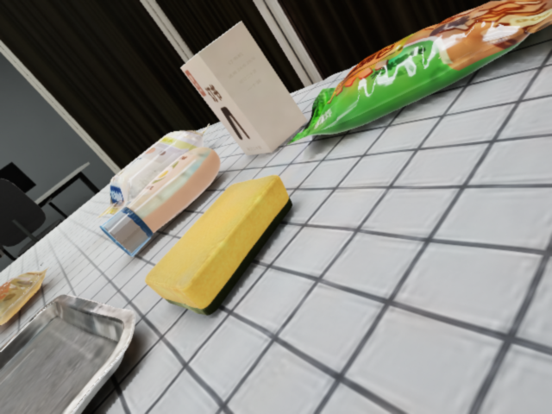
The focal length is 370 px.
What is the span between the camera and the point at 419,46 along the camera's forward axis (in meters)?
0.285

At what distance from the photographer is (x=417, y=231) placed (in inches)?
7.22

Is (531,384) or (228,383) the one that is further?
(228,383)

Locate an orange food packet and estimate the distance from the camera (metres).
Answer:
(10, 291), 0.534 metres

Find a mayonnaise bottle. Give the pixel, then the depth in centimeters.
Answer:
[163,200], 40.9 centimeters

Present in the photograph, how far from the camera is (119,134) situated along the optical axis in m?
1.485

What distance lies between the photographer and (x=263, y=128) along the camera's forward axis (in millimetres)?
411

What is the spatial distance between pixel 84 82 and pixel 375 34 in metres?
1.081

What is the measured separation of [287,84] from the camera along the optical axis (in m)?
1.131

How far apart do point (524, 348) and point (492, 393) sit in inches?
0.72

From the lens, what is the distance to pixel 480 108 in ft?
0.782

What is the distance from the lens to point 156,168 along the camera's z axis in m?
0.590

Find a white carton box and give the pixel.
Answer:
(234, 81)

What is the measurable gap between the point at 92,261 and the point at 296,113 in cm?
35.1

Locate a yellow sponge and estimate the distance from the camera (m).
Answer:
(185, 275), 0.224 m

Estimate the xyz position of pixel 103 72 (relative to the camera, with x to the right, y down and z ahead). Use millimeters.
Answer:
(-653, -507, 1386)

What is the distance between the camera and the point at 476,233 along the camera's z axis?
161 millimetres

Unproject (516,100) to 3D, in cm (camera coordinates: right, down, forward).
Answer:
(14.5, -6.4, 22.2)

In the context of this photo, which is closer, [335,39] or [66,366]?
[66,366]

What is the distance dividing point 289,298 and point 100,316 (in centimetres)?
17.7

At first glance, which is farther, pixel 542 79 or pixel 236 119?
pixel 236 119
